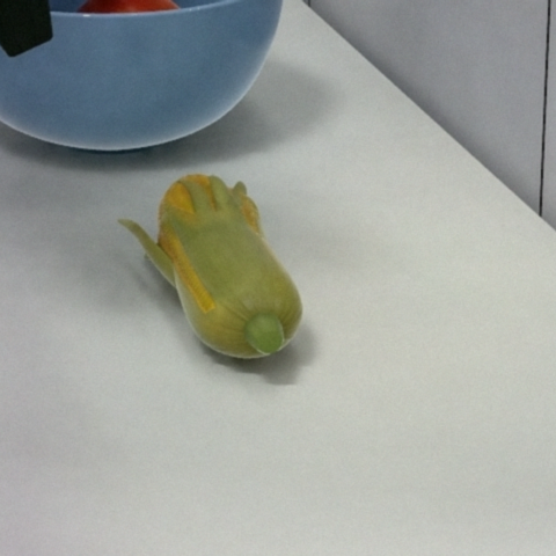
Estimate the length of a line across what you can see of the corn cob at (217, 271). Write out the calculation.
True size ≈ 4.9 cm
Edge pixels: (179, 297), (267, 239)
Apparent size = √((267 − 179)² + (297 − 239)²) = 105 px
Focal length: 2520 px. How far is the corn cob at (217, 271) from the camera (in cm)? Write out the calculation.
Depth = focal length × true size ÷ apparent size = 2520 × 4.9 ÷ 105 = 117.6 cm
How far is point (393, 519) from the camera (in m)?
1.011
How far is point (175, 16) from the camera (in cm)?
130.8
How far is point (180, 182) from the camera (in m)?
1.236
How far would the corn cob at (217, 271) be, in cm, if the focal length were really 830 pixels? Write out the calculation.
Depth = focal length × true size ÷ apparent size = 830 × 4.9 ÷ 105 = 38.7 cm
